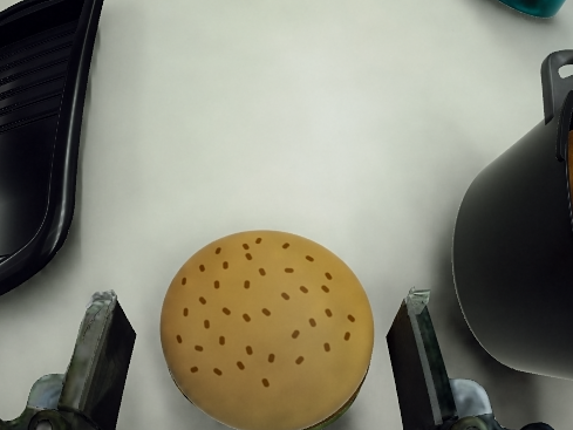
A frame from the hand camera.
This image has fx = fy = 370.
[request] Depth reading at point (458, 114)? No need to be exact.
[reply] Approximately 0.20 meters.
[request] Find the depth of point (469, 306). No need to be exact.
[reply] It's about 0.13 meters away.
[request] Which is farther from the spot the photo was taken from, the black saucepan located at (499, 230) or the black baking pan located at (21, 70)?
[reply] The more distant is the black baking pan.
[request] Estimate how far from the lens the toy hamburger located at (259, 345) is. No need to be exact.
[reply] 0.09 meters or so.
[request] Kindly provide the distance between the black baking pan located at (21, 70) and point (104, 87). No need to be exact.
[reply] Best guess: 0.09 meters.
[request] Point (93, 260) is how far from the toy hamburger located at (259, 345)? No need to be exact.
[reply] 0.12 meters
